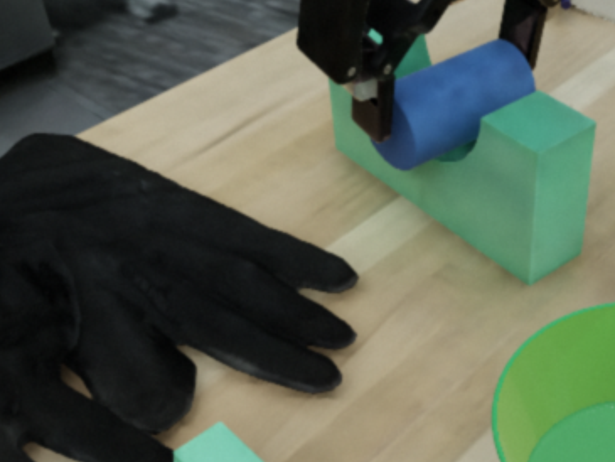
What is the depth value of the black glove located at x=246, y=272? Measure in metres. Return JSON. Answer: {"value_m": 0.431}
The surface at x=155, y=174 or the surface at x=295, y=68: which one is farther away from the camera? Return JSON. Answer: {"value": "surface at x=295, y=68"}
For the log: distance between the black glove located at x=246, y=272 and the surface at x=240, y=69? Measure in metres. Return JSON. Answer: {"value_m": 0.209}
how much farther is the surface at x=240, y=69 compared to the surface at x=470, y=380
Measure in metres. Return JSON. Answer: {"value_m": 0.216}
Could you estimate how much farther the surface at x=280, y=134 is from the camera than the surface at x=346, y=334? Measure in metres. Return JSON. Answer: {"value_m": 0.141}
What's the distance from my viewpoint to the surface at x=312, y=429? Measure in metres. Return JSON. Answer: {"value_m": 0.378}
